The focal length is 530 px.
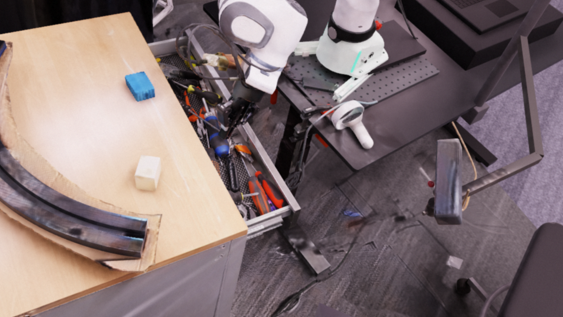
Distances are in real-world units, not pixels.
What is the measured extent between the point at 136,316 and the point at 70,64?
59.6cm

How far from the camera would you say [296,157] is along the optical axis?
156.7cm

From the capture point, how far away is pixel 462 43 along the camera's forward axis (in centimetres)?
165.8

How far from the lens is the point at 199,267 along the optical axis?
1061 mm

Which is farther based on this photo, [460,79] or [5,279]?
[460,79]

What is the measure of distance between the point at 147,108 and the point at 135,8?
1.413m

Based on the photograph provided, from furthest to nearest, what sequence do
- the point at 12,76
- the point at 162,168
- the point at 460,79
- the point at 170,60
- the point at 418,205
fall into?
1. the point at 418,205
2. the point at 460,79
3. the point at 170,60
4. the point at 12,76
5. the point at 162,168

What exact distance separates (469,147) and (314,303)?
1.104 metres

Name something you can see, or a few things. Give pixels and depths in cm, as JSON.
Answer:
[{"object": "hand controller", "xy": [358, 128], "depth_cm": 140.7}, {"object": "pale block", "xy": [145, 177], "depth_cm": 102.2}, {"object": "long curved strip", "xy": [70, 226], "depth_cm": 89.8}]

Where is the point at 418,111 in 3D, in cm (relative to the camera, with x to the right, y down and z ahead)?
(39.8, -13.5, 153.4)

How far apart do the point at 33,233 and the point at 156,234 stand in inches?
9.02

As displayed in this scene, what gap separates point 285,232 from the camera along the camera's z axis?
6.618 feet

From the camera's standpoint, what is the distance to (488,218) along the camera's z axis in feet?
7.482

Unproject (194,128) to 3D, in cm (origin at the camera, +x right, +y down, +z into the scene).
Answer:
(-21.8, -7.5, 133.4)

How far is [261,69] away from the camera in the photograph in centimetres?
111.9

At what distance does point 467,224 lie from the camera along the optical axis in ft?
7.354

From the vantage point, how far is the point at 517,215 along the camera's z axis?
2.315 metres

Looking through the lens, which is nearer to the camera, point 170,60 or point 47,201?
point 47,201
